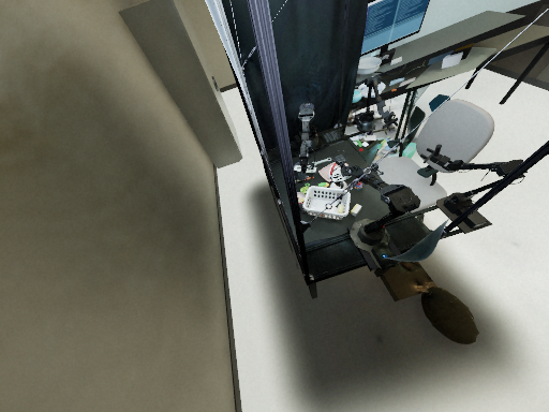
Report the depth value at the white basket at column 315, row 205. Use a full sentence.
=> The white basket at column 315, row 205 sits 1293 mm from the camera.
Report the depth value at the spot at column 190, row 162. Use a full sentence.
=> The spot at column 190, row 162 sits 1989 mm from the camera.
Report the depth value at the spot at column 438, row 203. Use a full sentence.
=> The spot at column 438, row 203 sits 1103 mm from the camera.
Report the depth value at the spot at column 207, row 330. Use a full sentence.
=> The spot at column 207, row 330 sits 1270 mm from the camera.
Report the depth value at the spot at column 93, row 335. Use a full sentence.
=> The spot at column 93, row 335 sits 627 mm from the camera.
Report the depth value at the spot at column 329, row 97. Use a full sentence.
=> The spot at column 329, row 97 sits 1486 mm from the camera.
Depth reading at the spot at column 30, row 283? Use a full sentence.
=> The spot at column 30, row 283 is at a depth of 523 mm.
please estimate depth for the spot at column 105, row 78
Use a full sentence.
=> The z-distance from the camera to the spot at column 105, row 78 is 1117 mm.
